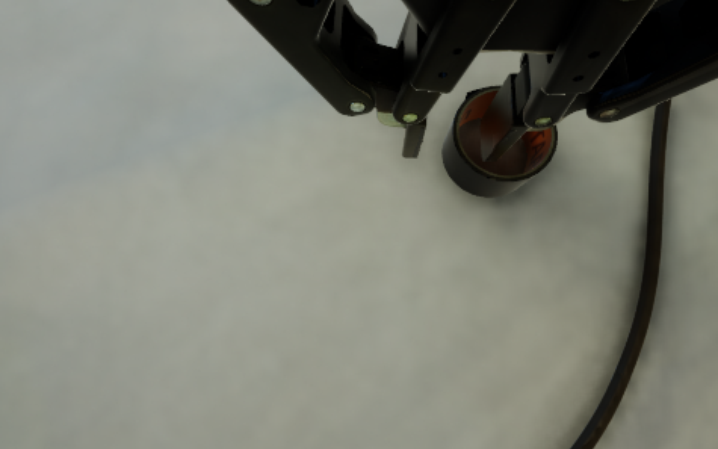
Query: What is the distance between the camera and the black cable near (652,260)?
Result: 6.5 in
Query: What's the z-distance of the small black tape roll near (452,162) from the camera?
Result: 6.7 in
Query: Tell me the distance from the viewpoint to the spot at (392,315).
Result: 6.8 in
